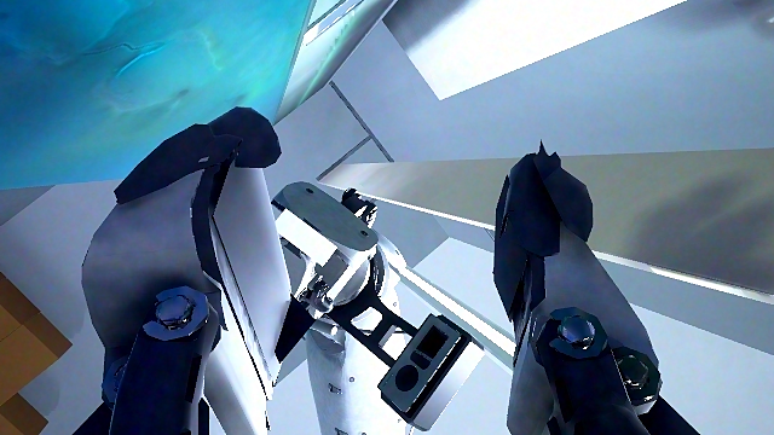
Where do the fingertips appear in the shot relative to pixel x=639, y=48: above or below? below
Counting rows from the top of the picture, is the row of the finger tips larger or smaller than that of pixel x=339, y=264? smaller
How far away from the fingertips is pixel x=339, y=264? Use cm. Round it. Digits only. 23
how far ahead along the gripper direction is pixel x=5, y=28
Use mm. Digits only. 201
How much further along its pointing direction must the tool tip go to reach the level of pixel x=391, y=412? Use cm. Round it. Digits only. 13
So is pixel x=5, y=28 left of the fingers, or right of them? left
